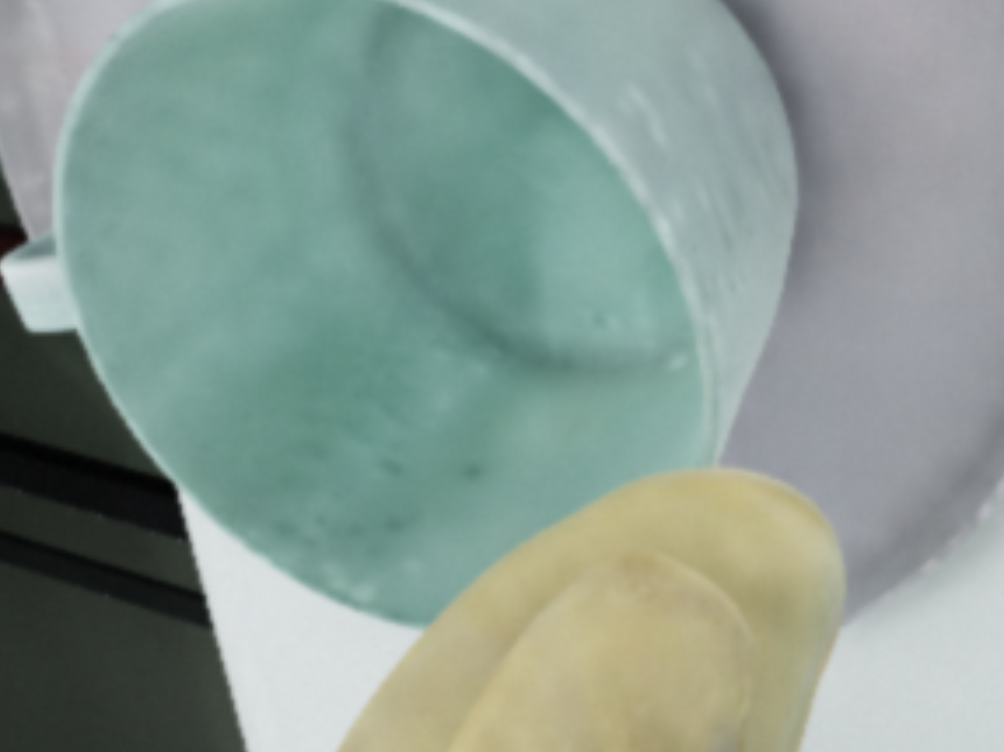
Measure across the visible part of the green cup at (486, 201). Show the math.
True size: about 14.2 cm
Edges: (119, 410), (757, 49)
Apparent size = sqrt((757 - 119)^2 + (410 - 49)^2) = 733 px
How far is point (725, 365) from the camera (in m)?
0.181
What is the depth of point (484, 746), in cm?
9.2
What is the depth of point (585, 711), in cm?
9.6
